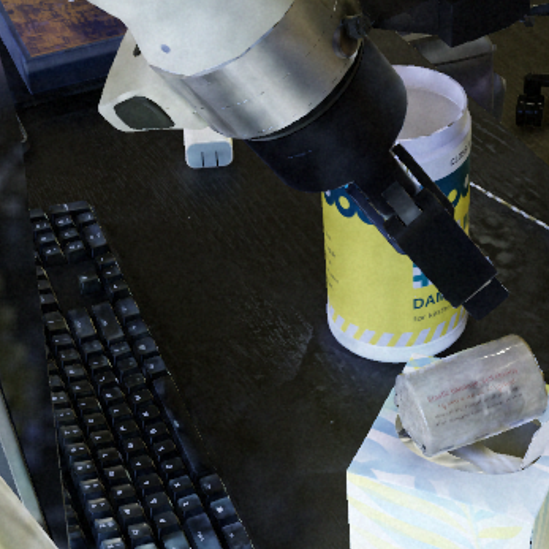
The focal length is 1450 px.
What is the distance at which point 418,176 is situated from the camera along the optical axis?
2.302 feet

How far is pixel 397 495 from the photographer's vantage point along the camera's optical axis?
2.676 ft

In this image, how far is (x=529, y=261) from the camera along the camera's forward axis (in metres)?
1.176

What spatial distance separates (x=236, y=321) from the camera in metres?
1.140

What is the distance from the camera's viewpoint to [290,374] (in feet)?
3.564

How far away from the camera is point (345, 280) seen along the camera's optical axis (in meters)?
1.059

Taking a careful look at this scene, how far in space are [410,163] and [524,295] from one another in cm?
46.6

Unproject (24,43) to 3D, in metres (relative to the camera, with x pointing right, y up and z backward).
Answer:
(-0.244, 0.225, -1.425)

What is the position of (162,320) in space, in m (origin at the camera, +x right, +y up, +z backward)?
(-0.089, -0.036, -1.147)

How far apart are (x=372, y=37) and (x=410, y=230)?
859mm

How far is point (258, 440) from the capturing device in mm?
1032

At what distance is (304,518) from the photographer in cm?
96.9

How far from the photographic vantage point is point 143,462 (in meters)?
0.971

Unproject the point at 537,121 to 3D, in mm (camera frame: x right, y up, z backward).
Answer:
(475, 277, -2641)
